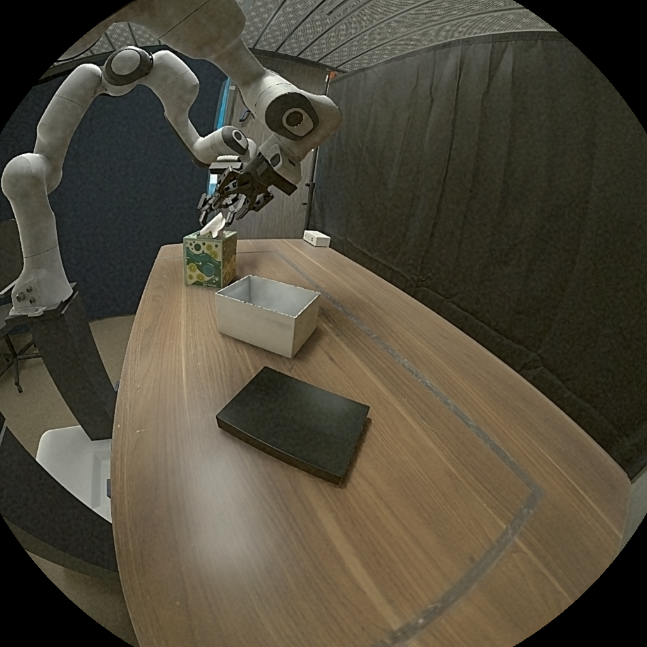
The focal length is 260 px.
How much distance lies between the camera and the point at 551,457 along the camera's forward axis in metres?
0.265

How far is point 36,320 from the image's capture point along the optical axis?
355 mm

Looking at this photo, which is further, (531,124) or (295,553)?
(531,124)

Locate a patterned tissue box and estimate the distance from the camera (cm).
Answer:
[207,262], 57.5 cm

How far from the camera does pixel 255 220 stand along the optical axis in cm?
215.0

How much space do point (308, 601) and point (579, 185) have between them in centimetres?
72.2

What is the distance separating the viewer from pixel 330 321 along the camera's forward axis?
1.801ft

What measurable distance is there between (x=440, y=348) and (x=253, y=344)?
1.258 feet

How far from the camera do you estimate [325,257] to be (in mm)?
981

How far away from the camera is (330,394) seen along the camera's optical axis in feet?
1.100

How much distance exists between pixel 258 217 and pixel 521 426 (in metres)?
2.334

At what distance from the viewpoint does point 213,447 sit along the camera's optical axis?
25.8cm

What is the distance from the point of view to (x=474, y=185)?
491 millimetres

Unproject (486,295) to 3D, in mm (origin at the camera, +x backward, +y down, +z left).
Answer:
(-529, -67, -387)

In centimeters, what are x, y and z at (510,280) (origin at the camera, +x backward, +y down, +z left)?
(-46.3, -9.4, -41.5)

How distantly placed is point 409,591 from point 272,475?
19.1cm

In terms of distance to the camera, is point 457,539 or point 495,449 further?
point 495,449

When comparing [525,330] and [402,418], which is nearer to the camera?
[402,418]
